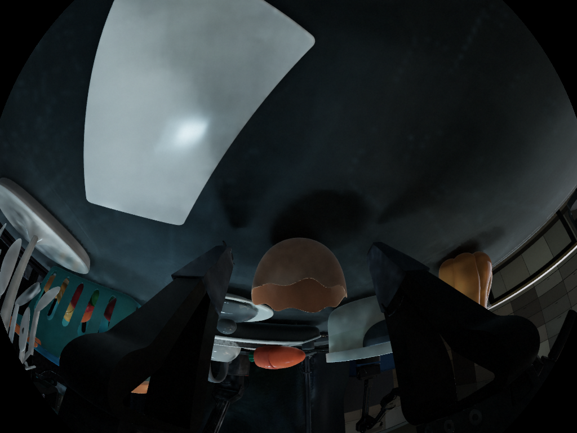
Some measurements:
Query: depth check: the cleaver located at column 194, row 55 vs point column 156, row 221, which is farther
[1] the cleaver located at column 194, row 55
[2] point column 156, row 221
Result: 2
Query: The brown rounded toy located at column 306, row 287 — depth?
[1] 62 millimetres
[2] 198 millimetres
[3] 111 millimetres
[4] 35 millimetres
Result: 3
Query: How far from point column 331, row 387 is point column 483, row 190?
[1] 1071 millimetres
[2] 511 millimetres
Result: 1
